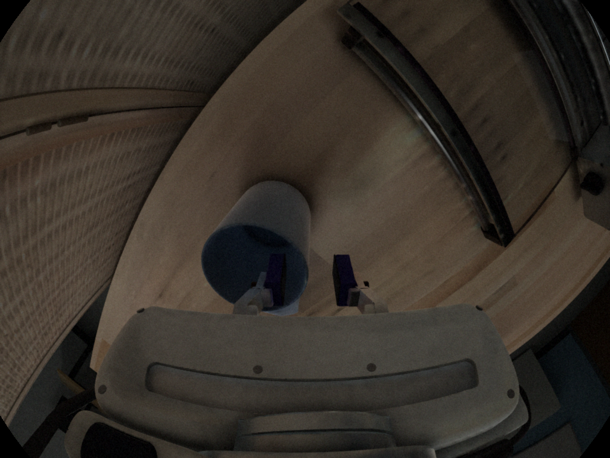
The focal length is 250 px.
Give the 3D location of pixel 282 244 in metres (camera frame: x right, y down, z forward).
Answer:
(-0.025, 0.017, 0.271)

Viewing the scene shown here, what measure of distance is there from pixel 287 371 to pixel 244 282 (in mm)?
132

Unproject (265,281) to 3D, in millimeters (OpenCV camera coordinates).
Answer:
(-24, 32, 148)

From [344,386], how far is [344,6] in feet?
0.757

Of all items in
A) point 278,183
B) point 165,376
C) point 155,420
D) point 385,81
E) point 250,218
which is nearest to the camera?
point 155,420

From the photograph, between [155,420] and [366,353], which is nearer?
[155,420]

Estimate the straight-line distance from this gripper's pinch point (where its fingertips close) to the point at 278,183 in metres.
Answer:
0.087

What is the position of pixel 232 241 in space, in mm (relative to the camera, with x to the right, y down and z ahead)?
(-69, 12, 229)

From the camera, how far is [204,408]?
0.068 meters

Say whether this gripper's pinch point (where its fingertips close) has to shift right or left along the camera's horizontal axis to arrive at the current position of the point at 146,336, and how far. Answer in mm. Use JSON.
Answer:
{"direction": "left", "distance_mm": 81}

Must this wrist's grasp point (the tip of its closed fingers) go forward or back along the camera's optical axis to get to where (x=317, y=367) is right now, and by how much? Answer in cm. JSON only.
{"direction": "back", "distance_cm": 9.5}

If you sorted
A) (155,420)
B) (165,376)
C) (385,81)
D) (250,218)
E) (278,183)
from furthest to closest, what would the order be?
(278,183) > (385,81) > (250,218) > (165,376) > (155,420)

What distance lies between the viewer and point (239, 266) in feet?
0.723

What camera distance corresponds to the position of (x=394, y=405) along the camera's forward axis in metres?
0.072

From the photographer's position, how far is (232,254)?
22.1 centimetres

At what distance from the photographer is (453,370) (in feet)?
0.268

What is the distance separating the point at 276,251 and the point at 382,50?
21.4cm

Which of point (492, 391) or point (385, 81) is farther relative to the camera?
point (385, 81)

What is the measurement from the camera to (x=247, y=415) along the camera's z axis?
6.8 centimetres

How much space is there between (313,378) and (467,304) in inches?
3.76

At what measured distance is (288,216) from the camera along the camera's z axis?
0.587 feet

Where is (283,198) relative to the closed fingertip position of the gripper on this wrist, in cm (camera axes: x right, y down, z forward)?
(-2.1, -5.1, 1.8)

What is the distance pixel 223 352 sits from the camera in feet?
0.306

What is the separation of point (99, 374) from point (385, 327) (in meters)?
0.131

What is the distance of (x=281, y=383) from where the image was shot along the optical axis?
3.30 inches

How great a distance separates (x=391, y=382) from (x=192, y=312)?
0.329ft

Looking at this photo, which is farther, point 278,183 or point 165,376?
point 278,183
